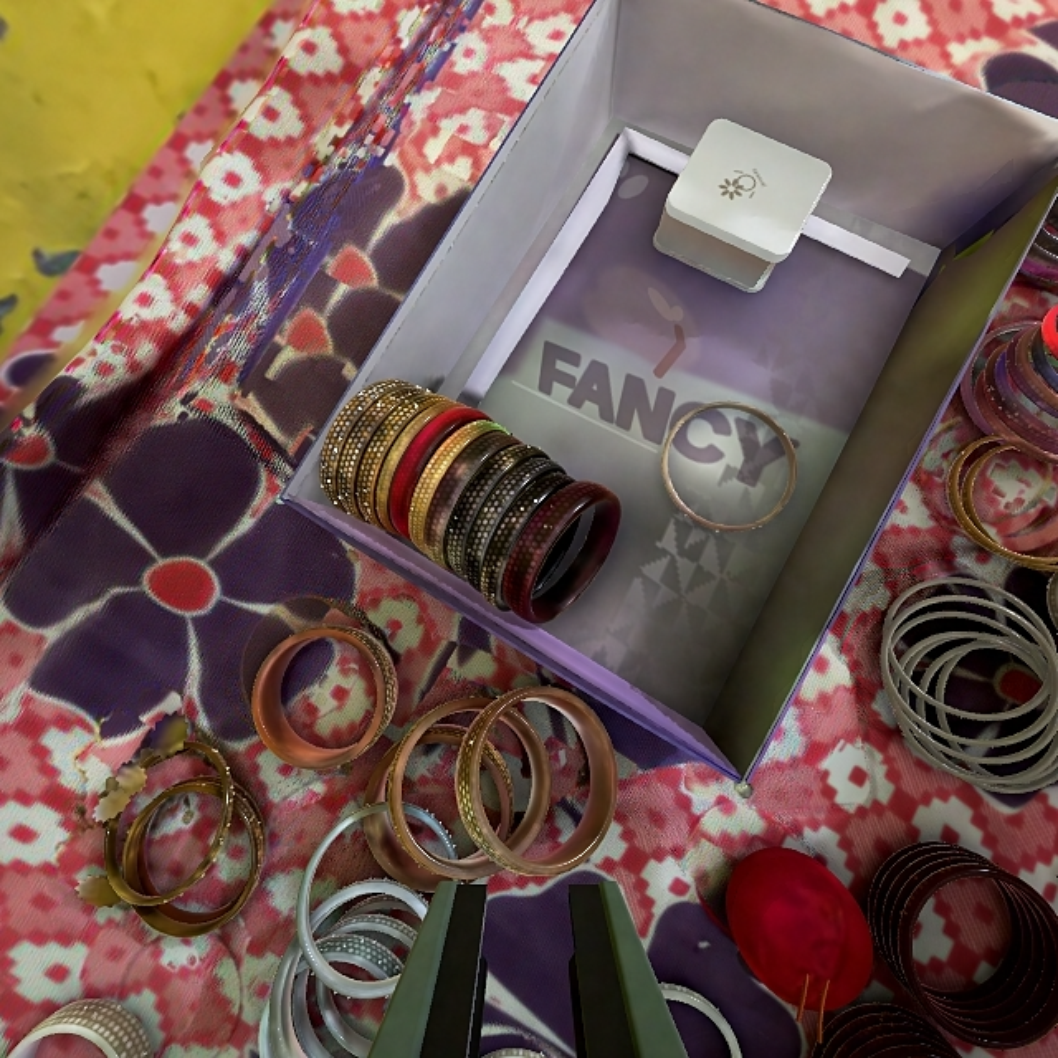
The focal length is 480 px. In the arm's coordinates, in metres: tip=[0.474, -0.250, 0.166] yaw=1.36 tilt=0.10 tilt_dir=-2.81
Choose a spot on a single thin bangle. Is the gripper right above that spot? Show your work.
Single thin bangle: at (665, 465)
Going straight down, the gripper lands at: (539, 777)
Offset right in the image ≈ 0.063 m
Offset up in the image ≈ 0.145 m
Image right, in the arm's axes = (cos(yaw), sin(yaw)) = (cos(1.36), sin(1.36)) = (0.209, 0.978)
Image up, in the arm's axes = (-sin(yaw), cos(yaw)) = (-0.978, 0.209)
Move = offset right * image right + offset up * image up = 0.063 * (0.209, 0.978) + 0.145 * (-0.978, 0.209) = (-0.129, 0.092) m
New position = tip + move = (0.474, -0.250) + (-0.129, 0.092) = (0.345, -0.158) m
Length of the move = sqrt((-0.129)^2 + 0.092^2) = 0.158 m
Lined up (within 0.02 m)? 0.158 >= 0.02, so no
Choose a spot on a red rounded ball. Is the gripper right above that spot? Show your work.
Red rounded ball: at (800, 953)
Going straight down, the gripper lands at: (539, 777)
Offset right in the image ≈ 0.099 m
Offset up in the image ≈ -0.051 m
Image right, in the arm's axes = (cos(yaw), sin(yaw)) = (cos(1.36), sin(1.36)) = (0.209, 0.978)
Image up, in the arm's axes = (-sin(yaw), cos(yaw)) = (-0.978, 0.209)
Move = offset right * image right + offset up * image up = 0.099 * (0.209, 0.978) + (-0.051) * (-0.978, 0.209) = (0.071, 0.086) m
New position = tip + move = (0.474, -0.250) + (0.071, 0.086) = (0.545, -0.164) m
Length of the move = sqrt(0.071^2 + 0.086^2) = 0.112 m
Lined up (within 0.02 m)? 0.112 >= 0.02, so no
